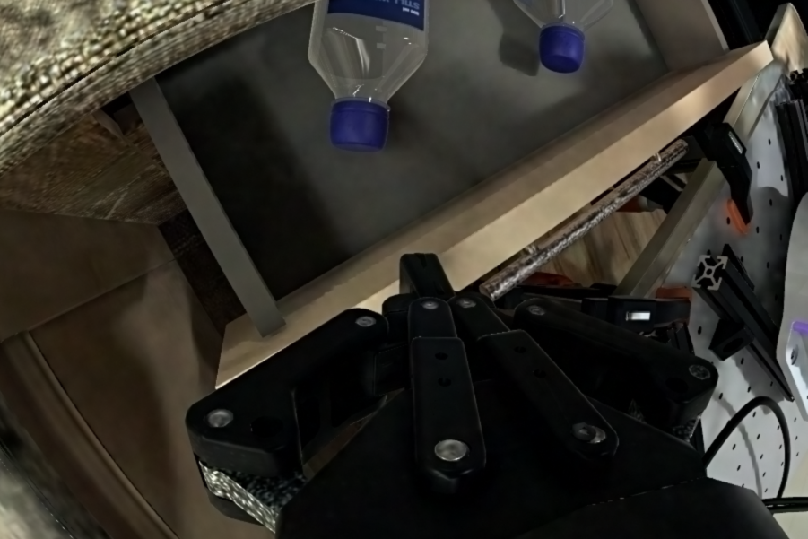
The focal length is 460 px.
Which direction and how far sideways to align the fingertips with the spot at (697, 323)? Measure in cm.
right: 23.0
Please report the left/right offset of the spot at (183, 85) from the gripper. Measure in cm.
left: 11.5
To have my jaws aim straight at the spot at (183, 85), which way in my camera view: up or down?
up
How far in front of the tool tip does the spot at (697, 323) sit along the approach axis, ignoring sideways offset? Measure in cm.
6.1
What is the projected distance from the fingertips to the spot at (183, 85) along the approach direction? Measure in cm.
11.2
